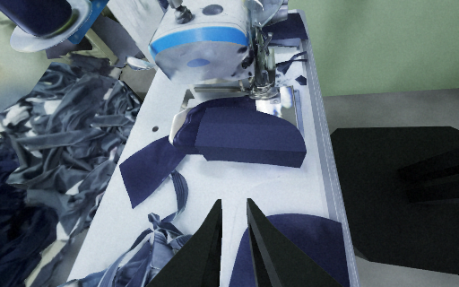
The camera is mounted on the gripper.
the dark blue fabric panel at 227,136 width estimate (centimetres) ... 9
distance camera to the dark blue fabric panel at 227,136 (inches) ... 9
